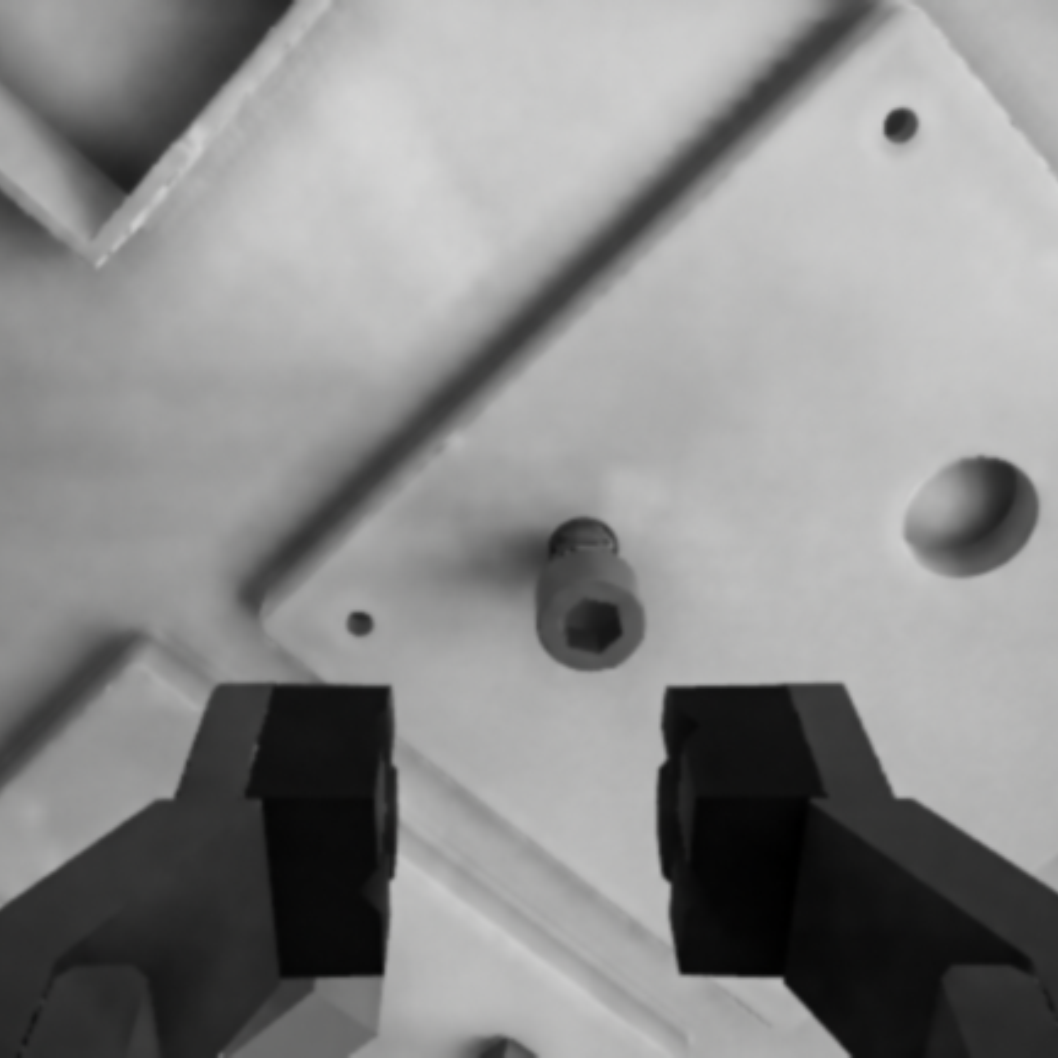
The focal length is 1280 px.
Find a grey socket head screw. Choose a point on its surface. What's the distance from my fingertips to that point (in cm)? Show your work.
Where the fingertips would meet: pixel (527, 739), depth ≈ 11.3 cm
Grey socket head screw: pixel (574, 584), depth ≈ 14.7 cm
Ahead = object depth - fingertip depth = 14.7 - 11.3 = 3.4 cm
Right of the fingertips ≈ 0.6 cm
Down from the fingertips ≈ -1.2 cm
Distance = sqrt(ahead^2 + right^2 + down^2) = sqrt(3.4^2 + 0.6^2 + (-1.2)^2) = 3.7 cm
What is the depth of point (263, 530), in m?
0.17
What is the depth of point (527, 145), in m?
0.15
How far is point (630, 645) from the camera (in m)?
0.15
